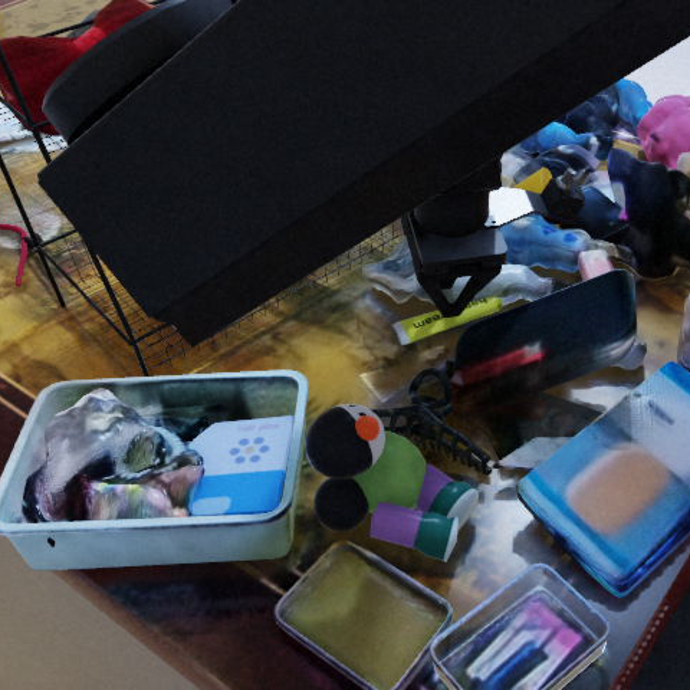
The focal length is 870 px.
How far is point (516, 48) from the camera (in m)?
0.251
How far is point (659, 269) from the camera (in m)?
0.787
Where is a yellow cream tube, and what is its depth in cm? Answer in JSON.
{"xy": [407, 329], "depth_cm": 75.5}
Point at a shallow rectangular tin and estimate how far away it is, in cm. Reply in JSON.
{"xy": [352, 603], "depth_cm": 56.2}
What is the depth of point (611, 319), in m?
0.630
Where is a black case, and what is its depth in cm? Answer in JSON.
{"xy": [512, 396], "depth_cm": 65.2}
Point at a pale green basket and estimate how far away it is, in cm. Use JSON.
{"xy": [147, 536], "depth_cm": 57.0}
